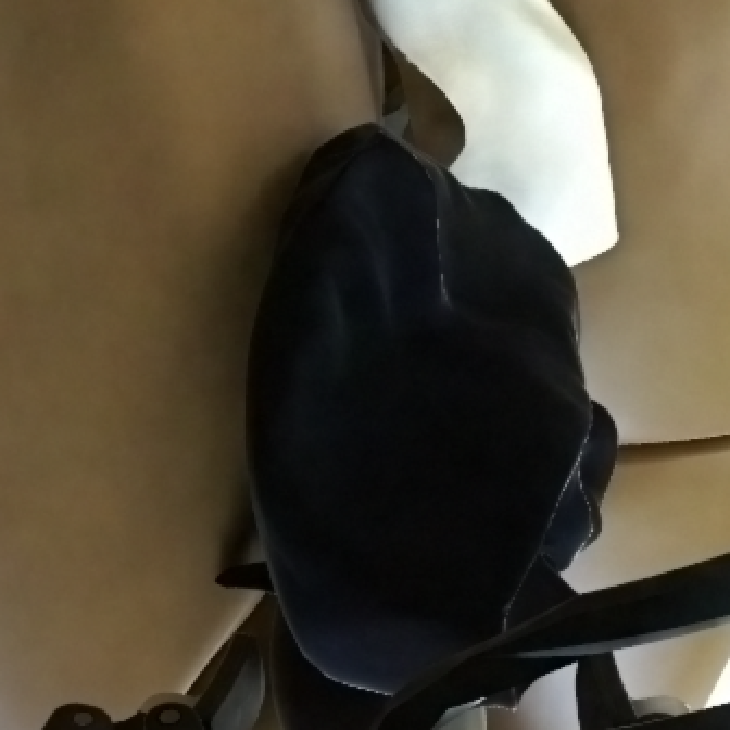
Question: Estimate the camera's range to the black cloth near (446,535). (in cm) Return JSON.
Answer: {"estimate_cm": 14.2}

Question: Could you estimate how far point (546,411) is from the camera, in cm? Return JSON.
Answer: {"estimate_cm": 17.4}

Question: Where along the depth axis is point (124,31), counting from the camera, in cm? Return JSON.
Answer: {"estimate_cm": 13.7}

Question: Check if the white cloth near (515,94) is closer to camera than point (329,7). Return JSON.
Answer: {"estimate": false}

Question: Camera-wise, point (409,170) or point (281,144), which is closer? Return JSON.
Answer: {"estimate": "point (409,170)"}

